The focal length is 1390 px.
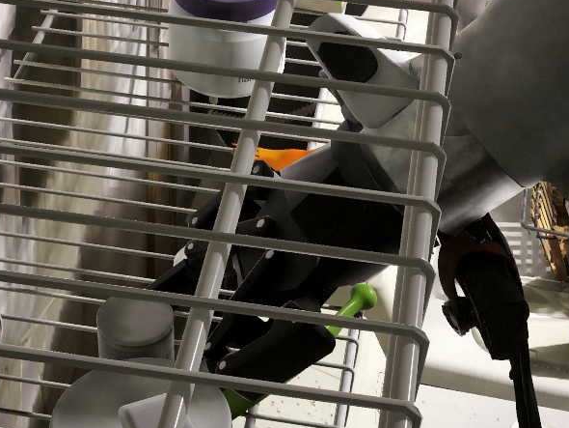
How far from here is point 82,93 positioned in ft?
4.877

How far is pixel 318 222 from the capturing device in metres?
0.706

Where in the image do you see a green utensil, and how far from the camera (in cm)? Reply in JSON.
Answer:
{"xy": [366, 294], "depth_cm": 89.2}

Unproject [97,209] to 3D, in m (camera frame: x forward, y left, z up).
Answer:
(1.660, 0.223, 0.006)

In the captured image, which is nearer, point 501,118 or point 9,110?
point 501,118

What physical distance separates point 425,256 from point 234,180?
5.8cm

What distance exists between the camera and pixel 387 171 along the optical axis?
682 mm

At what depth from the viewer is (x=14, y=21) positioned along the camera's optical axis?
1.186 meters

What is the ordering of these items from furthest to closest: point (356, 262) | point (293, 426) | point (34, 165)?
1. point (293, 426)
2. point (34, 165)
3. point (356, 262)

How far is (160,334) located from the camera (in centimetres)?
74.8

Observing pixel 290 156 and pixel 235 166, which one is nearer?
pixel 235 166

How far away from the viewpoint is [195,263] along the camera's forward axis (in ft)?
2.579

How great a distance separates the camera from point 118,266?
72.84 inches

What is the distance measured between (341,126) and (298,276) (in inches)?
3.22

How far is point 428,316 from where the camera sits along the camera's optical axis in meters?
1.342

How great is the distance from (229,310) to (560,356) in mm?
1002

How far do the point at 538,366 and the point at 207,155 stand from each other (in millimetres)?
1385

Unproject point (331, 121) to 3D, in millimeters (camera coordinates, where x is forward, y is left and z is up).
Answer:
(1058, -36, 70)
